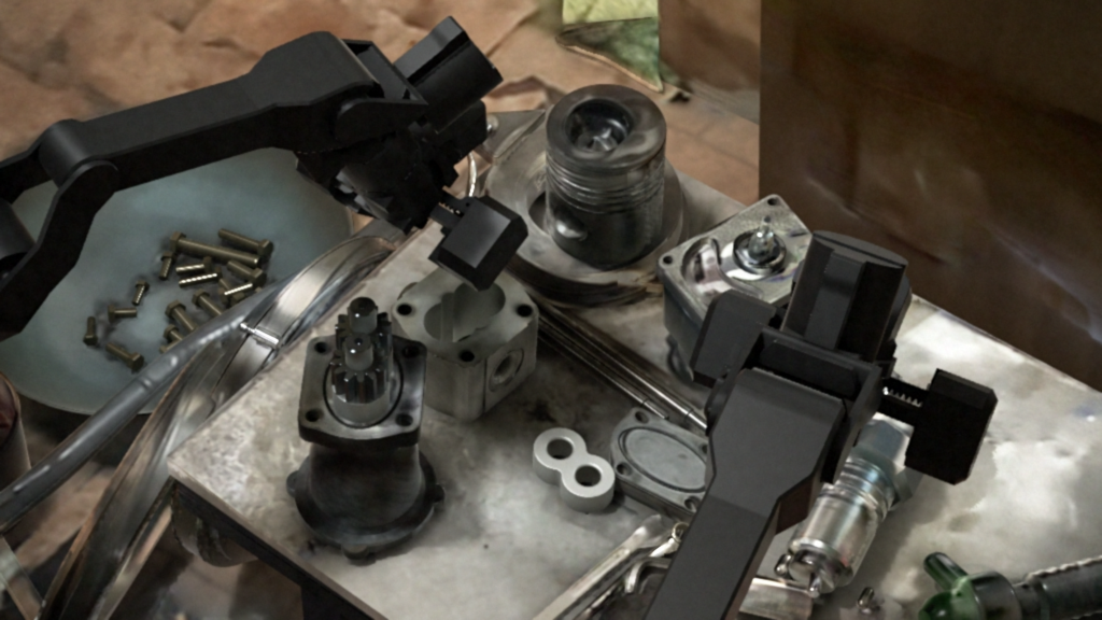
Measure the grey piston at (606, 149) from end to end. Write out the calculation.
Actual span ≈ 14.9 cm
Edges: (606, 83), (606, 264)
Span in pixels = 264 - 83 = 181 px
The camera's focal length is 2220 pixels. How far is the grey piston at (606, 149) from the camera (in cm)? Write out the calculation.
Depth = focal length × actual span / span in pixels = 2220 × 14.9 / 181 = 182.8 cm
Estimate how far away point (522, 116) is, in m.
1.925
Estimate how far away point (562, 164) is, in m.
1.754
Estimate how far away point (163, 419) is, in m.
1.802
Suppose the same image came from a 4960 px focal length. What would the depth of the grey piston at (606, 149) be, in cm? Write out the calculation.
Depth = focal length × actual span / span in pixels = 4960 × 14.9 / 181 = 408.3 cm
